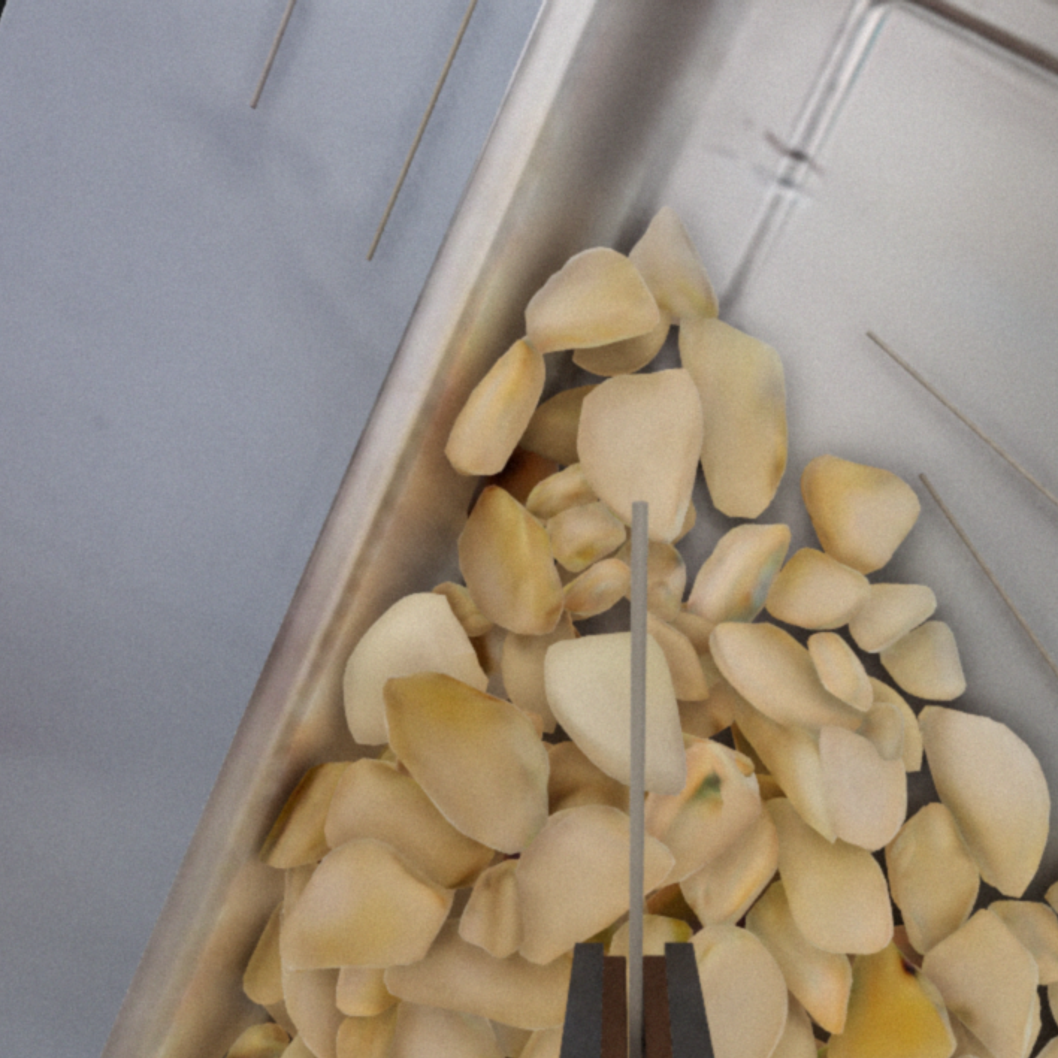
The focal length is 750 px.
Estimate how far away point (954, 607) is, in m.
0.204
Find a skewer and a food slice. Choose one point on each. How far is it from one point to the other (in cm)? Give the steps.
Skewer: at (635, 862), depth ≈ 8.0 cm
Food slice: at (513, 547), depth ≈ 16.7 cm
Offset in the image plane ≈ 4.5 cm
Depth offset = 16.7 - 8.0 = 8.7 cm
Straight-line distance = sqrt(offset in the image plane^2 + depth offset^2) = sqrt(4.5^2 + 8.7^2) = 9.8 cm
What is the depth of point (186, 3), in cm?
19.3
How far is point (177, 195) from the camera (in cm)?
19.8
